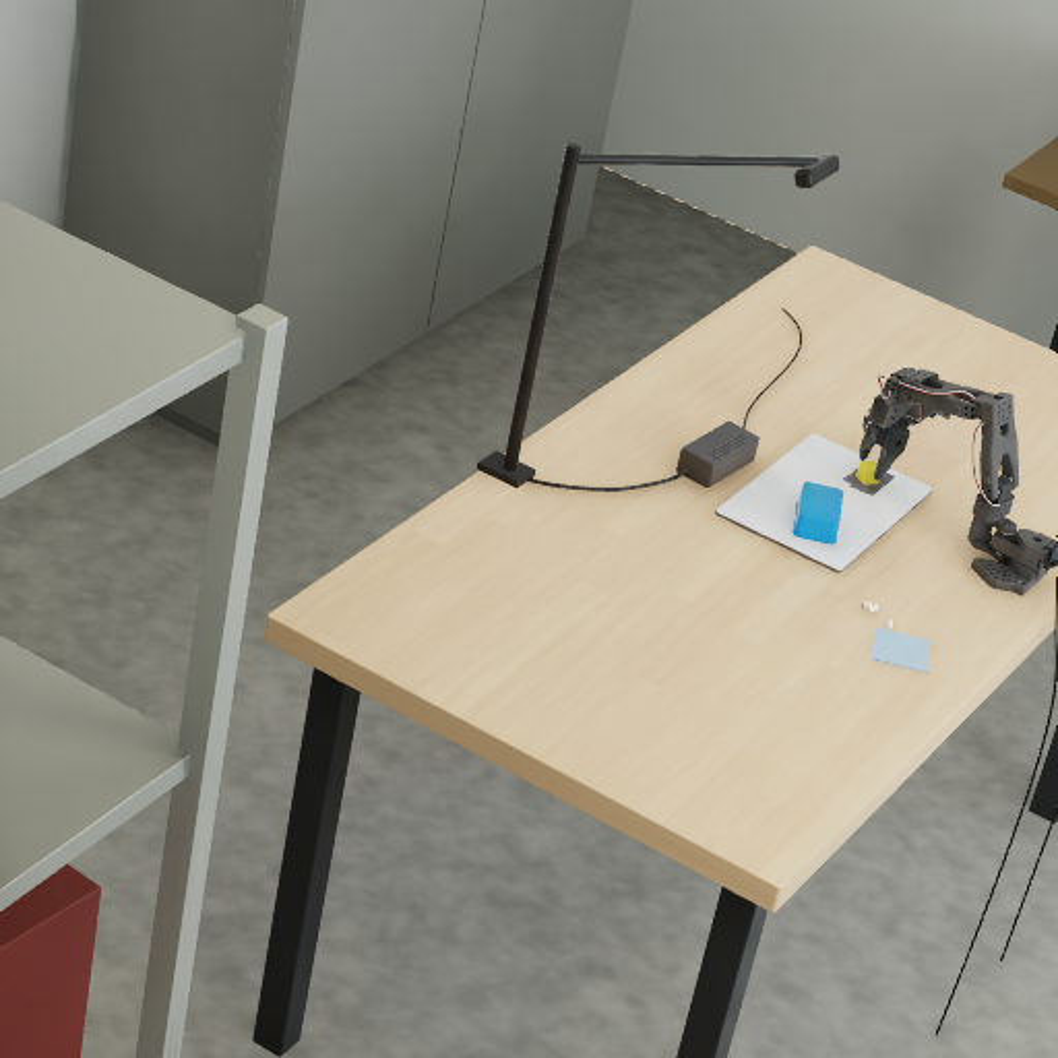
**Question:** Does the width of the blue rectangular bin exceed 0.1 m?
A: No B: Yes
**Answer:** A

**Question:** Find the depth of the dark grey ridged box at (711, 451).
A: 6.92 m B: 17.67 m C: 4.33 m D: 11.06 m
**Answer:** C

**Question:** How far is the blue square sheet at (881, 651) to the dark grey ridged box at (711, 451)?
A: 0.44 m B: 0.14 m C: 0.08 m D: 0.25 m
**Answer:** A

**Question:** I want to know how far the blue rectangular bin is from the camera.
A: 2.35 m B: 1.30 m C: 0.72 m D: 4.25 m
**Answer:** D

